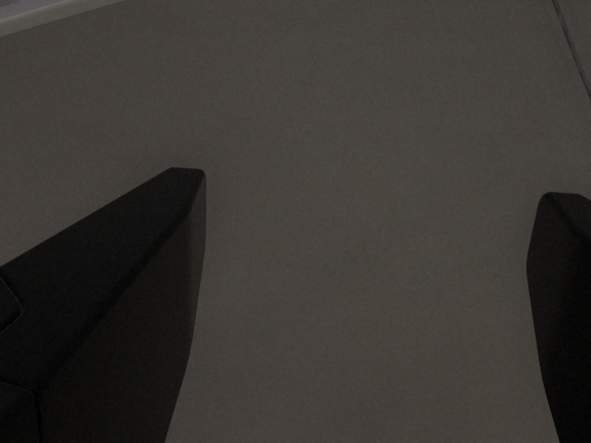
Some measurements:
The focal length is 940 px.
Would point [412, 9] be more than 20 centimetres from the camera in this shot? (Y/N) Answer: N
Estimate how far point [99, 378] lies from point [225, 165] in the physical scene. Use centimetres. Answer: About 8.2 centimetres
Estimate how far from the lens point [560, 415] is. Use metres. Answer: About 0.094 metres
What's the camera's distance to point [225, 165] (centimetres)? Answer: About 14.8 centimetres
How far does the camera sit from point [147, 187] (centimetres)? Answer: About 9.5 centimetres
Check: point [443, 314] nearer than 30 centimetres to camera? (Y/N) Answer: Y
